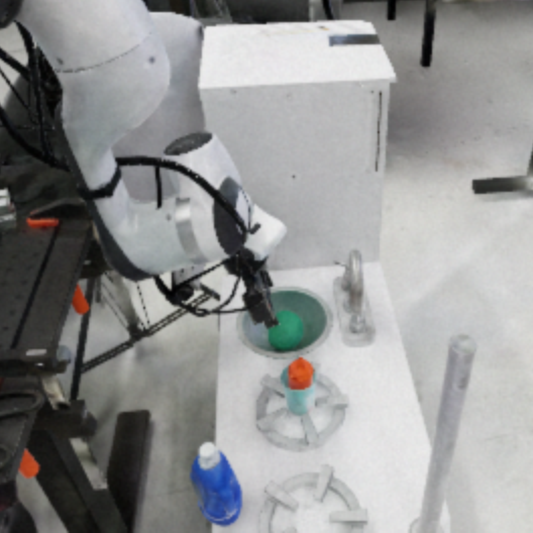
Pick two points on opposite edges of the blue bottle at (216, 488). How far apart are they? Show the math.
True span ≈ 5.5 cm
Edges: (195, 496), (238, 482)
Apparent span = sqrt((238 - 195)^2 + (496 - 482)^2) = 45 px
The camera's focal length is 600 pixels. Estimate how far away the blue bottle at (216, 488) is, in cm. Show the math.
Distance = focal length * true span / apparent span = 600 * 5.5 / 45 = 73.3 cm
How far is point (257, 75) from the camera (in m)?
0.942
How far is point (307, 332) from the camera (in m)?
1.091
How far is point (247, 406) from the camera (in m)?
0.905
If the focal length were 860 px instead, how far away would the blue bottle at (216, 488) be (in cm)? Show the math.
Distance = focal length * true span / apparent span = 860 * 5.5 / 45 = 105.1 cm
